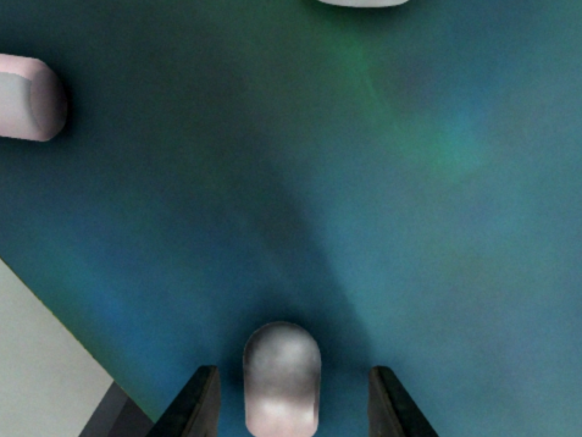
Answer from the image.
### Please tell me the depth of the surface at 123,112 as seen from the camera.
Estimated at 7.8 cm.

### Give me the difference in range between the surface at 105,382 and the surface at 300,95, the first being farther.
99.6 cm.

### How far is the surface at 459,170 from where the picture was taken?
Maybe 8.2 cm.

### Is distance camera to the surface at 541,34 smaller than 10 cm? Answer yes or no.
Yes.

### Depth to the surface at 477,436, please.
Depth: 11.0 cm.

